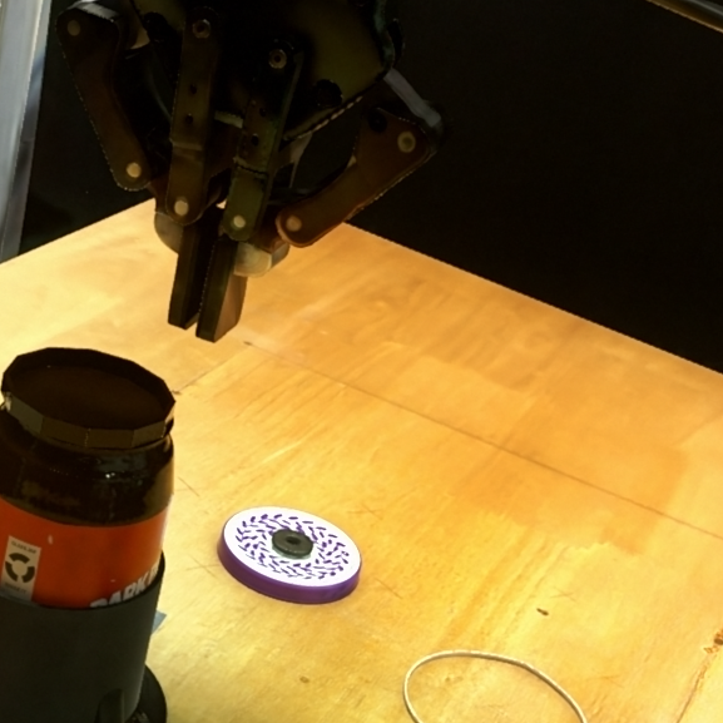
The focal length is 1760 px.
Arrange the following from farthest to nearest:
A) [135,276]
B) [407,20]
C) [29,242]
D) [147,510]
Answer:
[29,242], [407,20], [135,276], [147,510]

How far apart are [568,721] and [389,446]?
225mm

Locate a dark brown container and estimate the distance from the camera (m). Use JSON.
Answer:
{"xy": [88, 495], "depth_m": 0.592}

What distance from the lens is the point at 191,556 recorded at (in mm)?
782

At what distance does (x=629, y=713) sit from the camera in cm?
75.8

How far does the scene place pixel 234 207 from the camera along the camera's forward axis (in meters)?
0.55

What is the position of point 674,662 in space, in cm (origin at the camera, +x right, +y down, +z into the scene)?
(14.3, 13.7, 80.4)

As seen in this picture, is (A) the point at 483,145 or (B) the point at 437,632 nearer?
(B) the point at 437,632

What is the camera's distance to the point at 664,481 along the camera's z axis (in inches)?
38.20

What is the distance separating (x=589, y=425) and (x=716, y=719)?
0.889 ft

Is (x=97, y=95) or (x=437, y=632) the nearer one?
(x=97, y=95)

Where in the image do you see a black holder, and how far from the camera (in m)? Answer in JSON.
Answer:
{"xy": [19, 674], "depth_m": 0.614}

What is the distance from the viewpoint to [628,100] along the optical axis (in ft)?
3.90

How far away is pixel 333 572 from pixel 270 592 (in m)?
0.03

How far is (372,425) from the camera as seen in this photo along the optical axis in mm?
943

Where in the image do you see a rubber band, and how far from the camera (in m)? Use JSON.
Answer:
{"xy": [479, 655], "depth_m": 0.766}

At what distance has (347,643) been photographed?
2.466 ft

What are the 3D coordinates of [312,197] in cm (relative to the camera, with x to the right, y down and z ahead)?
(-1.5, -5.0, 53.6)

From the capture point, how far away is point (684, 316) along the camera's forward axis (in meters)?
1.23

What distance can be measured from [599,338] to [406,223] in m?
0.18
